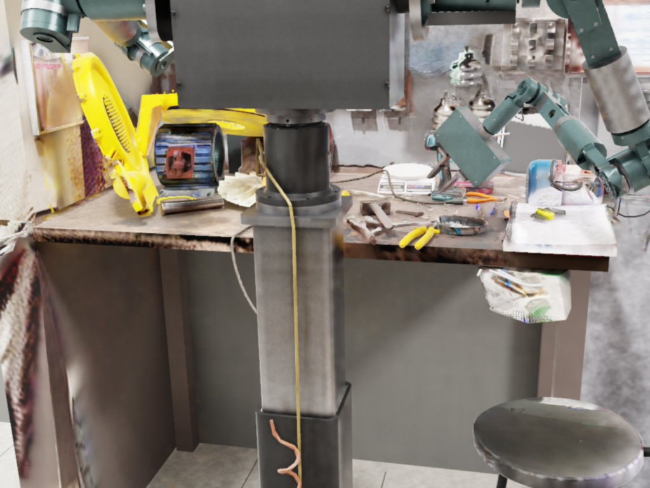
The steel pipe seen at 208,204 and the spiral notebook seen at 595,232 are 0.89 m apart.
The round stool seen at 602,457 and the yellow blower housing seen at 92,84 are 1.30 m apart.
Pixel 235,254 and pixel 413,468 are 0.91 m apart.
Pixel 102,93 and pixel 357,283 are 0.97 m apart.
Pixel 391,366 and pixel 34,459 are 1.08 m apart.
